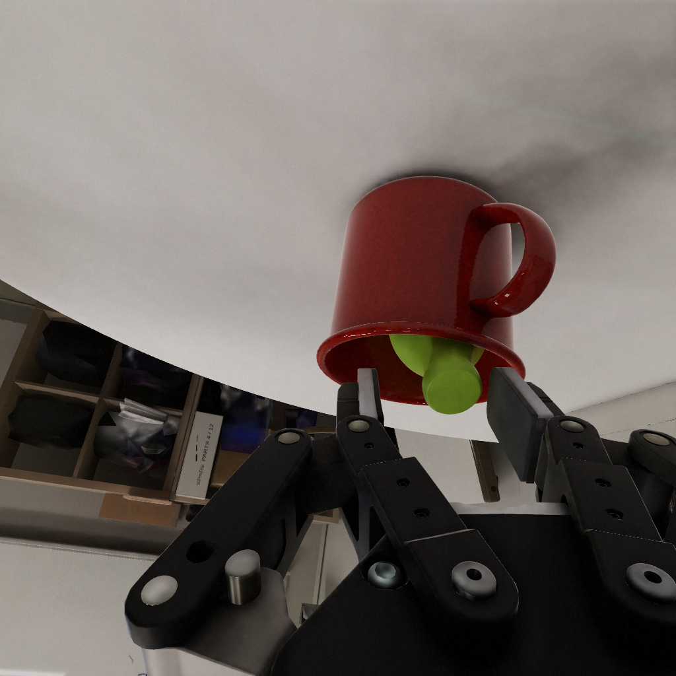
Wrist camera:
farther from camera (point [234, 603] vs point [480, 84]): point [480, 84]
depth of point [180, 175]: 0.237 metres
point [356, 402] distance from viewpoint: 0.149 metres
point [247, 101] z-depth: 0.191 metres
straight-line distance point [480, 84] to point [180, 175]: 0.147 metres
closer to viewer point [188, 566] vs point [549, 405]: point [188, 566]
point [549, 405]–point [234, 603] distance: 0.107 metres
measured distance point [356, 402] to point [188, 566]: 0.077 metres
